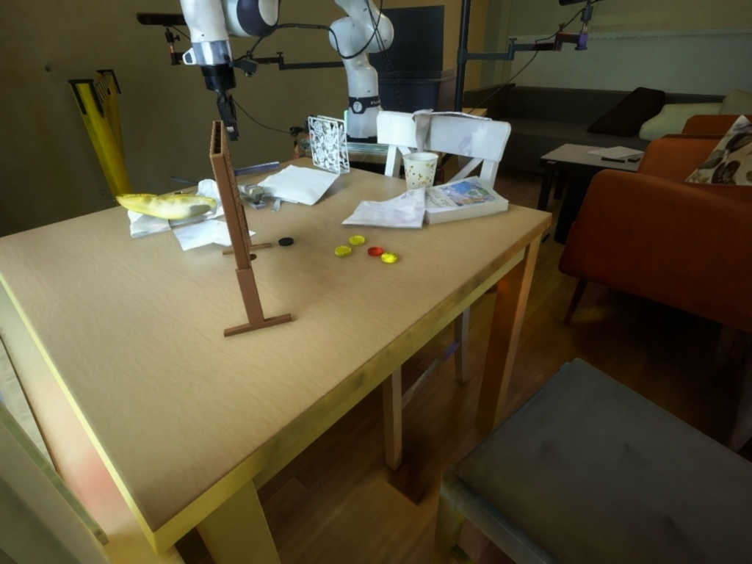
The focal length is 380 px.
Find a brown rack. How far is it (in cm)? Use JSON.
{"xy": [219, 164], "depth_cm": 44.5}
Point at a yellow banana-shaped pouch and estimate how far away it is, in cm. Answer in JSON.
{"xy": [174, 205], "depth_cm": 87.9}
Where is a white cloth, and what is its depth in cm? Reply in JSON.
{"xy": [419, 119], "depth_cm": 108.8}
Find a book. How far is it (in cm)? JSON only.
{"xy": [464, 197], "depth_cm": 92.1}
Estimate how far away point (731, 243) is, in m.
1.142
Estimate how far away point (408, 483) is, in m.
1.117
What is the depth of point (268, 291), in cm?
64.7
